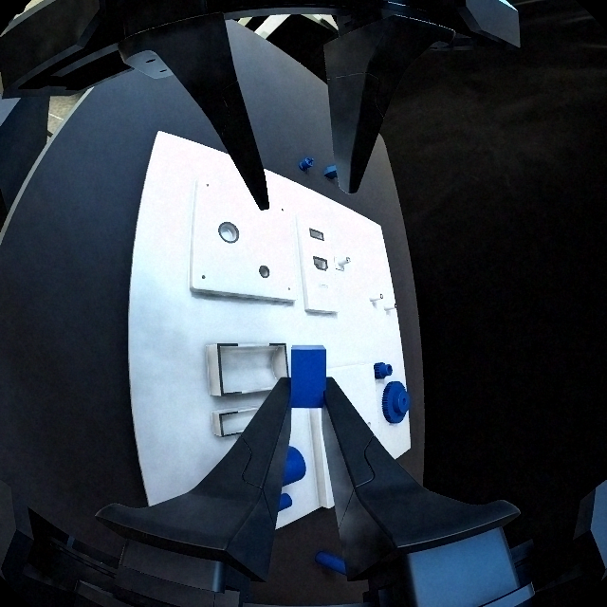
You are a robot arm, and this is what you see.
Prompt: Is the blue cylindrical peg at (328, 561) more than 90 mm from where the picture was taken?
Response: yes

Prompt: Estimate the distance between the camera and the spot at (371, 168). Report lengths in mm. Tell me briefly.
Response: The spot at (371, 168) is at a depth of 537 mm.

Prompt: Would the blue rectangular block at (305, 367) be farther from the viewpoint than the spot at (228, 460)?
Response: yes

